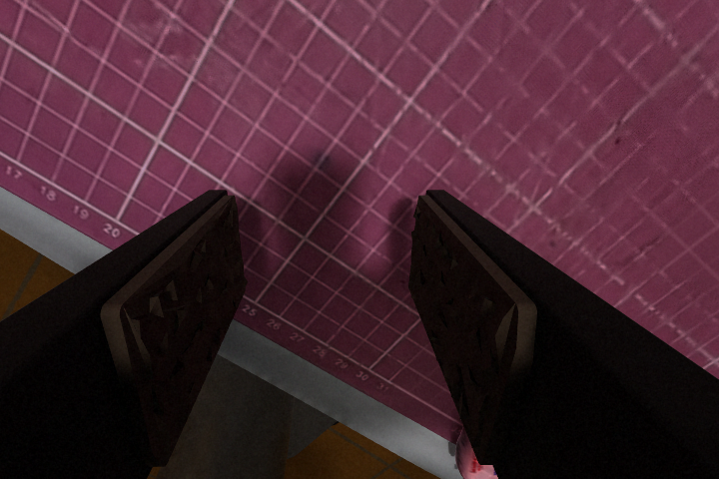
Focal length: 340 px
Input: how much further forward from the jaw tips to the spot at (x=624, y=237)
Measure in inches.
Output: About 1.0 inches.
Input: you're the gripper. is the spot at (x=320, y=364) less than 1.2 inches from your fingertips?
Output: No
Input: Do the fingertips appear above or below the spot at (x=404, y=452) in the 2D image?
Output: In the 2D image, the fingertips are above the spot at (x=404, y=452).
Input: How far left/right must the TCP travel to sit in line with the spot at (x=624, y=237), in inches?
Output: 3.7 inches to the right, approximately.
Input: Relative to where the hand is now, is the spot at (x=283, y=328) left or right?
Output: Left, as far as I can tell.
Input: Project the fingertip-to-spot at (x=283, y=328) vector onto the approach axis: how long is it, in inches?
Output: The spot at (x=283, y=328) is 1.1 inches ahead.
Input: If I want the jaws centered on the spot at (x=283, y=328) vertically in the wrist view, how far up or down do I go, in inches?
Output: It's 1.8 inches down.
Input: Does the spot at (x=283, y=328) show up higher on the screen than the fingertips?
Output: No.
